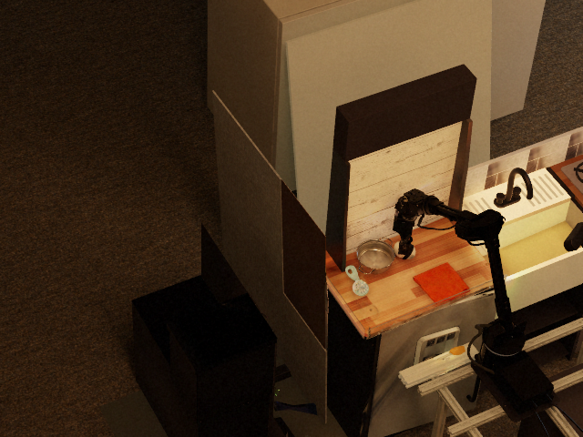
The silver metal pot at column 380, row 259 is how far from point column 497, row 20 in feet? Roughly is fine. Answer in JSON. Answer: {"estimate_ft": 4}
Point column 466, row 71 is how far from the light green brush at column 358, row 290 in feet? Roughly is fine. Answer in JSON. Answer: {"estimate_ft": 2}
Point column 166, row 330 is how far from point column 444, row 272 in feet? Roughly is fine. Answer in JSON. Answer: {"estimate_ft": 2}
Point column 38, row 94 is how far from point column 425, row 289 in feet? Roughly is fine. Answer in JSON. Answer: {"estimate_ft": 6}
